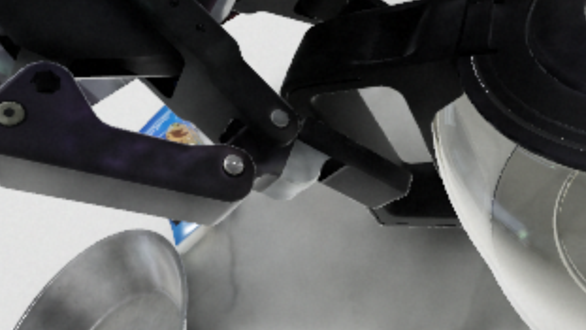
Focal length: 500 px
Estimate the distance between the camera and the spot at (176,6).
A) 0.260 metres
B) 0.546 metres
C) 0.124 metres
C)
how far away is the spot at (17,204) from the camera in this shot
A) 0.455 metres
B) 0.985 metres
A)
Estimate the camera's range to the spot at (328,136).
A) 0.084 metres
B) 0.136 metres
B)
I want to know how far the spot at (66,295) is from the camera.
A) 0.084 metres
B) 0.293 metres
C) 0.157 metres
D) 0.045 metres
B)
What is the depth value of the spot at (417,76)?
A) 0.123 metres
B) 0.184 metres
C) 0.414 metres
D) 0.276 metres
A)
Which has the larger depth value, the spot at (321,295) or the spot at (102,151)?
A) the spot at (102,151)
B) the spot at (321,295)
B)
What's the as-the-crow-flies distance from the spot at (17,204) to the spot at (176,6)?
A) 0.186 metres
B) 0.400 metres
B)
